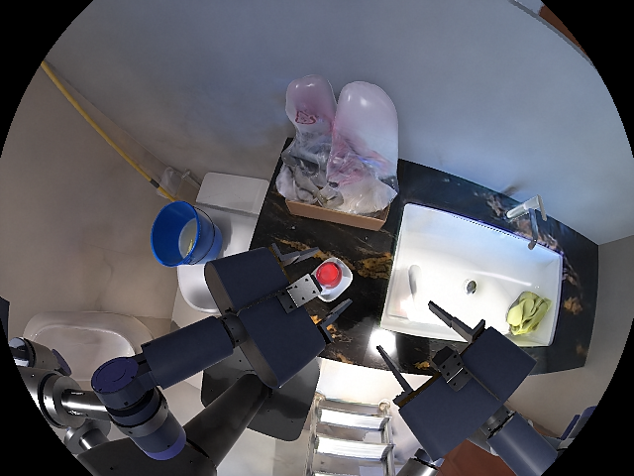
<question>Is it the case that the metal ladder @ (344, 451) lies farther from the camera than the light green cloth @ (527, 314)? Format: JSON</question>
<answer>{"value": true}</answer>
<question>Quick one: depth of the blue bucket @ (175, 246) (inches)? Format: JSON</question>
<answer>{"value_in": 35}</answer>
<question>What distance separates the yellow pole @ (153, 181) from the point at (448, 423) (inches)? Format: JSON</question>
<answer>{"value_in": 52}</answer>
